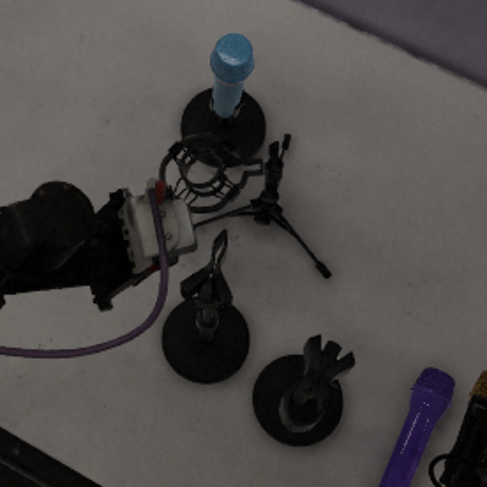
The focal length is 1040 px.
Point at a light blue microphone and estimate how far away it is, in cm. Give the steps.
Location: (230, 83)
Edges: (213, 75), (248, 75)
Apparent size = 248 − 213 = 35 px
Physical size ≈ 3.6 cm
Distance from the camera = focal length × physical size / apparent size = 1040 × 3.6 / 35 = 107.0 cm
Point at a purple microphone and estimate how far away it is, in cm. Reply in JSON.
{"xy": [404, 461], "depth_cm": 122.6}
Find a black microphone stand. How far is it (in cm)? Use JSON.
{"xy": [267, 210], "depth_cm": 131.6}
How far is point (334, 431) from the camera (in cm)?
127.7
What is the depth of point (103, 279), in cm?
91.7
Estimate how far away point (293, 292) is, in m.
1.34
